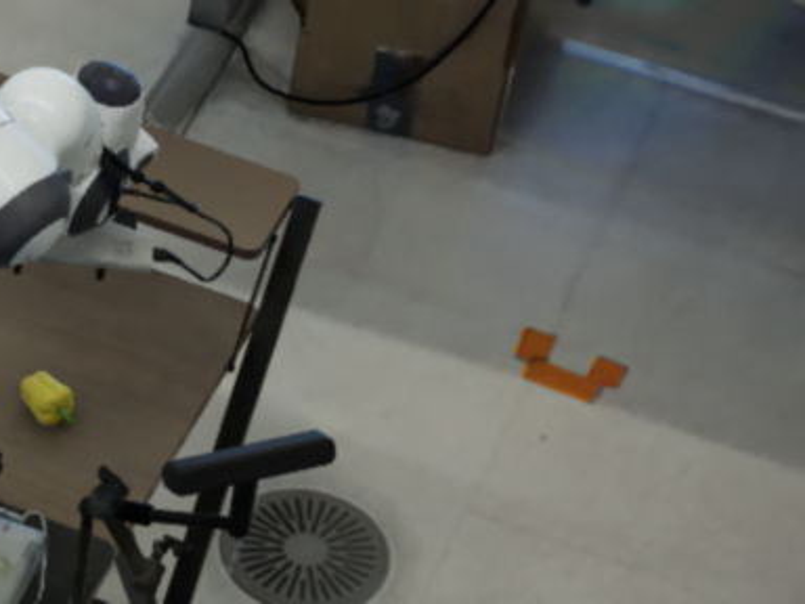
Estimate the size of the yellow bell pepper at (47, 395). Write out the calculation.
True size ≈ 6.1 cm
Endpoints: (47, 373), (47, 425)
Apparent size = 425 - 373 = 52 px
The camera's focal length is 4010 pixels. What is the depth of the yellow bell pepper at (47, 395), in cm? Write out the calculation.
Distance = focal length · true size / apparent size = 4010 · 6.1 / 52 = 470.4 cm
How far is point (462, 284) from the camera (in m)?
5.83
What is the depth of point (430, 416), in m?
5.63
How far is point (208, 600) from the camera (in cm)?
533.5
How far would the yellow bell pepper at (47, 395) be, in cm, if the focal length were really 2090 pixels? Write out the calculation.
Distance = focal length · true size / apparent size = 2090 · 6.1 / 52 = 245.2 cm
